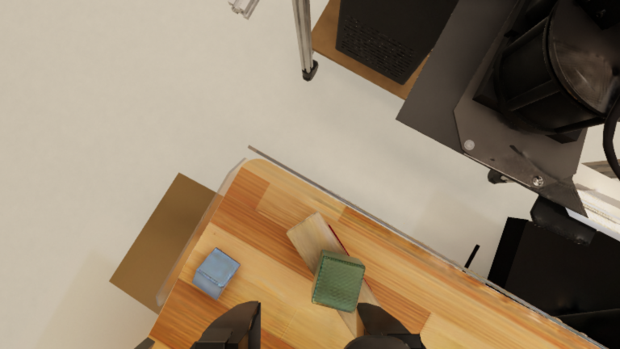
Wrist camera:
Q: Compute the norm of the vector from the green cube near column 334, row 282 to the blue block near column 216, row 272. Measure in metres. Just the number.
A: 0.136
Q: Work out how far pixel column 250, row 303 is from the camera's viewpoint. Measure in metres. Just the number.
A: 0.163
Q: how far away is pixel column 463, row 318 from pixel column 345, row 254
Measure in metres. Just the number.
A: 0.154
